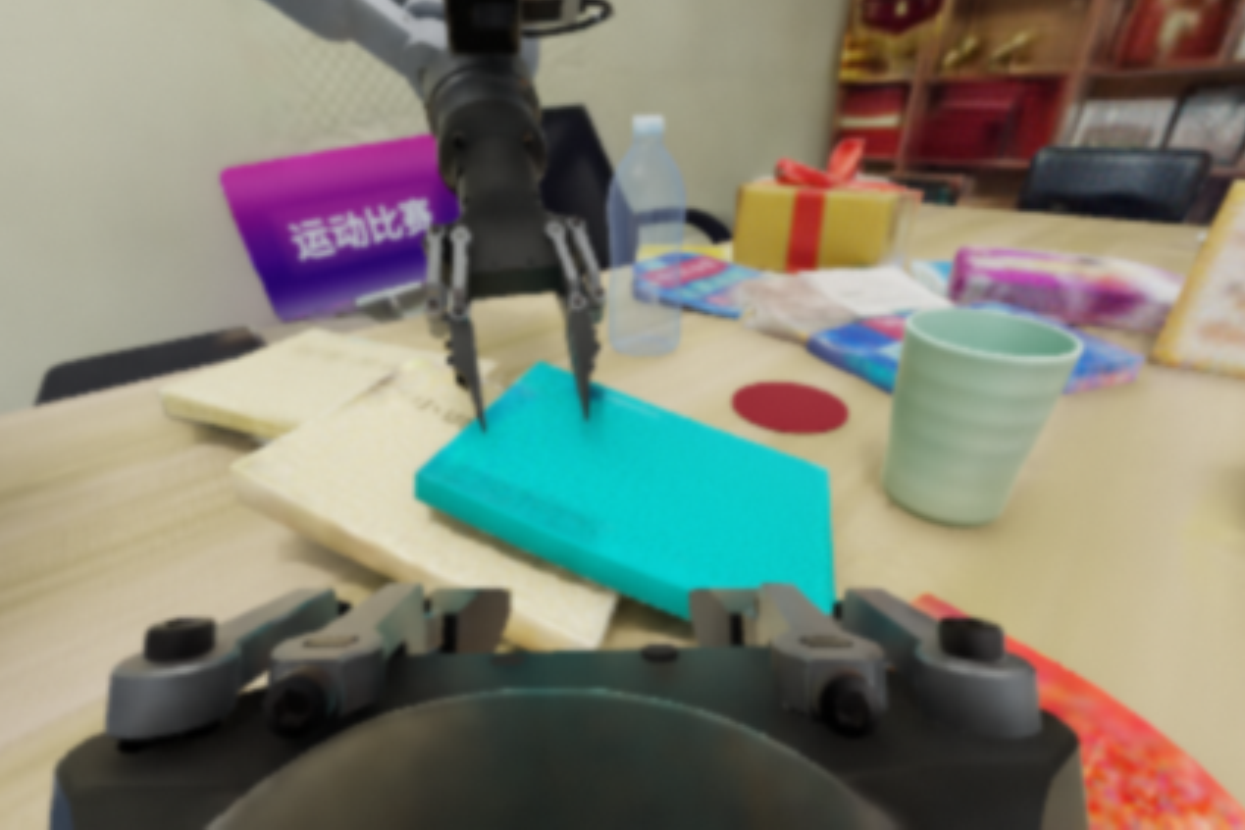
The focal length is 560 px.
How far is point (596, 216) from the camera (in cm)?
181.4
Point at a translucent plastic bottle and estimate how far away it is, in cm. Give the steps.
Pixel: (654, 236)
Opposite edges: (646, 133), (646, 356)
Span in pixels = 356 - 133 = 223 px
Real span ≈ 19.8 cm
Distance = focal length * real span / span in pixels = 560 * 19.8 / 223 = 49.7 cm
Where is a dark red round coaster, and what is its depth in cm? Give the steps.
Pixel: (784, 404)
Opposite edges: (733, 409), (846, 409)
Span in pixels = 846 - 733 = 113 px
Real span ≈ 9.1 cm
Distance = focal length * real span / span in pixels = 560 * 9.1 / 113 = 45.1 cm
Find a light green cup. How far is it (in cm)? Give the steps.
Pixel: (940, 442)
Opposite edges: (959, 529), (997, 312)
Span in pixels = sqrt((997 - 959)^2 + (529 - 312)^2) = 220 px
Real span ≈ 12.7 cm
Distance = focal length * real span / span in pixels = 560 * 12.7 / 220 = 32.3 cm
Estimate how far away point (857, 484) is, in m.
0.36
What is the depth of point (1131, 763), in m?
0.17
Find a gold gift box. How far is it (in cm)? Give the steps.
Pixel: (857, 222)
Opposite edges: (736, 212), (921, 202)
Span in pixels = sqrt((921 - 736)^2 + (212 - 202)^2) = 185 px
Real span ≈ 24.8 cm
Distance = focal length * real span / span in pixels = 560 * 24.8 / 185 = 75.1 cm
